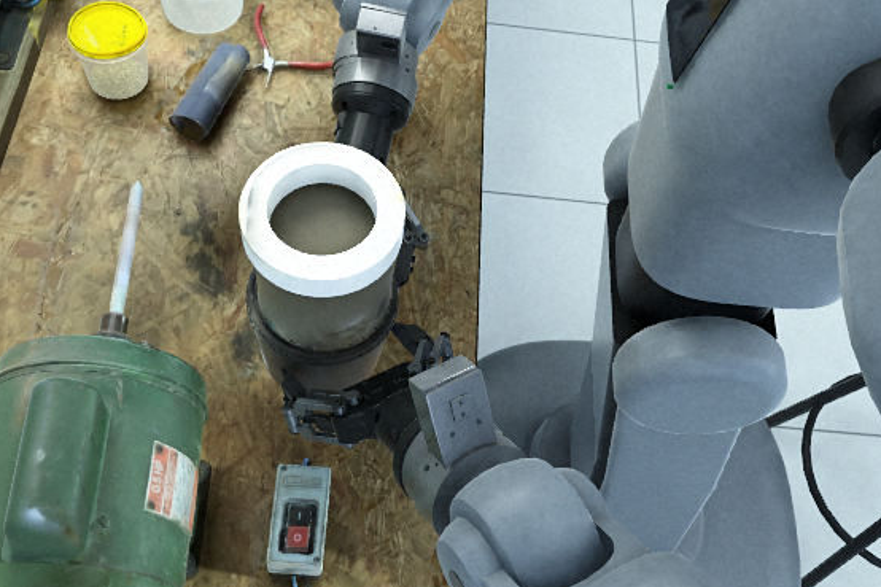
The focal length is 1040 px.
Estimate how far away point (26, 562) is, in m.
0.69
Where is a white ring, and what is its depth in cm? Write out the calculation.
Pixel: (287, 172)
Endpoints: (238, 219), (403, 219)
Size in pixels = 403 - 238 = 165 px
Physical size ≈ 11.3 cm
Distance from the camera = focal length × physical size / size in pixels = 1040 × 11.3 / 165 = 71.2 cm
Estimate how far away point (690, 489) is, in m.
1.13
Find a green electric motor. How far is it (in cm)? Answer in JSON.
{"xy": [81, 438], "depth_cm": 69.9}
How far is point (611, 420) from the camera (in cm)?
104.6
